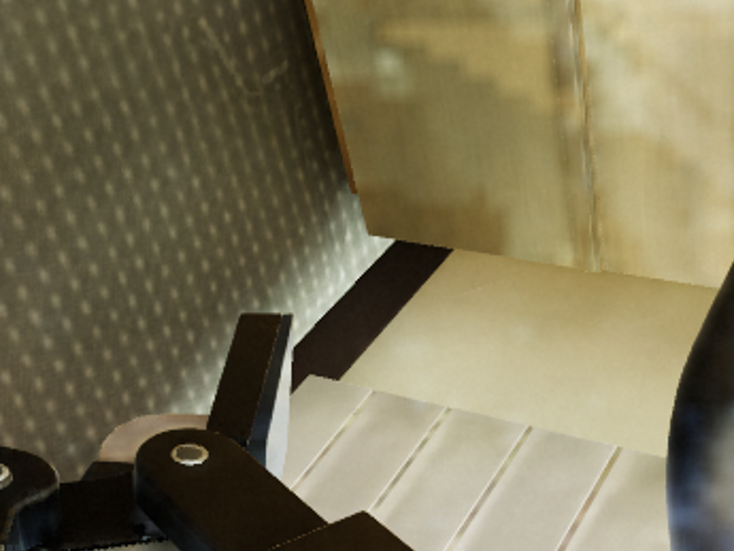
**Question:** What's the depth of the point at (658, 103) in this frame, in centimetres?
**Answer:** 97.0 centimetres

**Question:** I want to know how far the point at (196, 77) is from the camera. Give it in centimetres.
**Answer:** 107.6 centimetres

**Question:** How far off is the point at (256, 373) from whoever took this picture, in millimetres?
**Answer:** 136 millimetres

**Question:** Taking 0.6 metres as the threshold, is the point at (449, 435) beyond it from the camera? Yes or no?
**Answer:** yes

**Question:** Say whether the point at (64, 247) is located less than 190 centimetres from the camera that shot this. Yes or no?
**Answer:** yes

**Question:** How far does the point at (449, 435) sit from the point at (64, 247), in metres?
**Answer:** 0.380 metres

